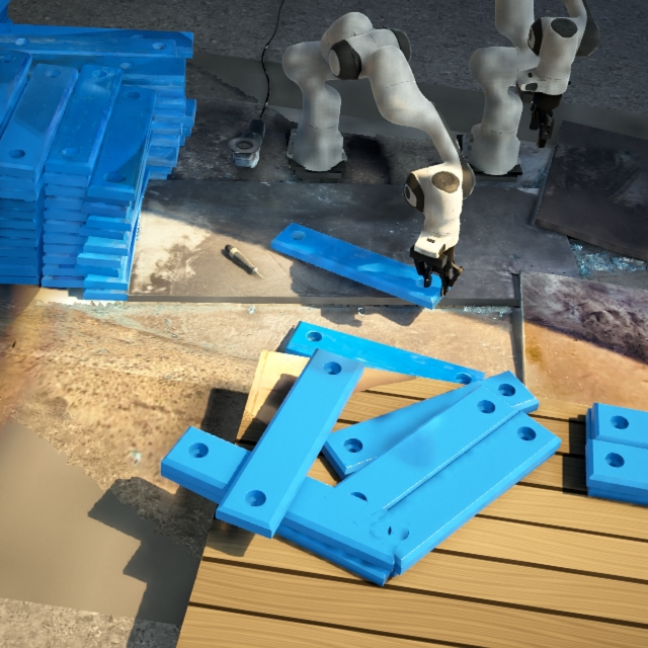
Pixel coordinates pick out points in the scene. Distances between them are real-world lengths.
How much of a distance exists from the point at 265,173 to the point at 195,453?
1.390 m

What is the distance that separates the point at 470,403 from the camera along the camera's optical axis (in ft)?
7.686

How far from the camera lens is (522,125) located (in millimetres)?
3728

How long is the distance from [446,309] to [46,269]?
3.456 feet

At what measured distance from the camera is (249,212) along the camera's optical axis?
3.201 metres

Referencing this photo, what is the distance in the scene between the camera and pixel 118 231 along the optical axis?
2829mm

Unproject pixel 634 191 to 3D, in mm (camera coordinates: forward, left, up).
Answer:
(3447, -953, 406)

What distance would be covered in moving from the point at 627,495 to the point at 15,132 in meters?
1.678

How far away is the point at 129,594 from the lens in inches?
84.82

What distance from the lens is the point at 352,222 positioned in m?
3.209

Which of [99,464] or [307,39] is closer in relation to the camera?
[99,464]

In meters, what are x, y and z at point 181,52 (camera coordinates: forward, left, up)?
(3.342, 0.424, 0.809)

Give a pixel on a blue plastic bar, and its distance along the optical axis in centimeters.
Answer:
(412, 286), 292.0 centimeters

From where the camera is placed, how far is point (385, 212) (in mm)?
3259

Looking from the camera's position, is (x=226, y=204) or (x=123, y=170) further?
(x=226, y=204)

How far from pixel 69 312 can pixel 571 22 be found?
1.464 m

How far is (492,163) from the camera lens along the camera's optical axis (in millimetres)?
3427
